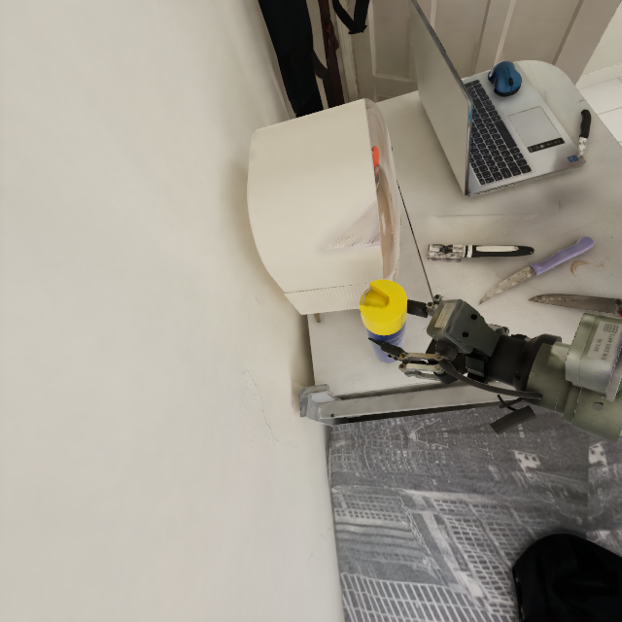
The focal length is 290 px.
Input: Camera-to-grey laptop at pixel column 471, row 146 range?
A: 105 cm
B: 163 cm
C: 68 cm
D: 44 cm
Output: C: 68 cm
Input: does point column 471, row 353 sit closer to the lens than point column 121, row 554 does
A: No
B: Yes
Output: A: No
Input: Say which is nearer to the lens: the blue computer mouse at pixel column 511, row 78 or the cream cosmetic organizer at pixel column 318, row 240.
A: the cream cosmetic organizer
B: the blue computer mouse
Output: A: the cream cosmetic organizer
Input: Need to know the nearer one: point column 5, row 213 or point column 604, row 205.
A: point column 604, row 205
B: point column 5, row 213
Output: B: point column 5, row 213
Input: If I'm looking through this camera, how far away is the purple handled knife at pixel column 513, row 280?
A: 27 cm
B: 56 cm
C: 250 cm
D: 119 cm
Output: B: 56 cm
